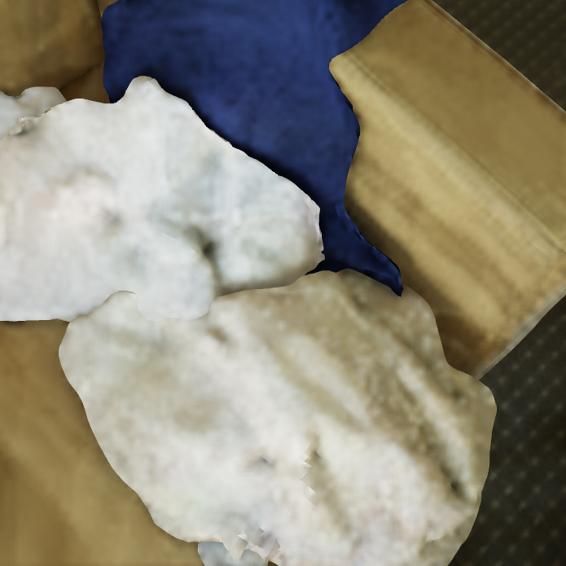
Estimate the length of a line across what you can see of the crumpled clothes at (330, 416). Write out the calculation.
Physical size ≈ 32.3 cm
Edges: (87, 416), (495, 416)
Size in the image = 495 - 87 = 408 px
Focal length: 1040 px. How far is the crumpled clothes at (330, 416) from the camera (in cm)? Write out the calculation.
Distance = focal length × physical size / size in the image = 1040 × 32.3 / 408 = 82.3 cm
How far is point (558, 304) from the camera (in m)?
1.458
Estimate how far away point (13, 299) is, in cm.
87.0
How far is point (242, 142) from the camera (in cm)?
82.4
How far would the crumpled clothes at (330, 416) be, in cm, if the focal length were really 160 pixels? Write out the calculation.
Distance = focal length × physical size / size in the image = 160 × 32.3 / 408 = 12.7 cm
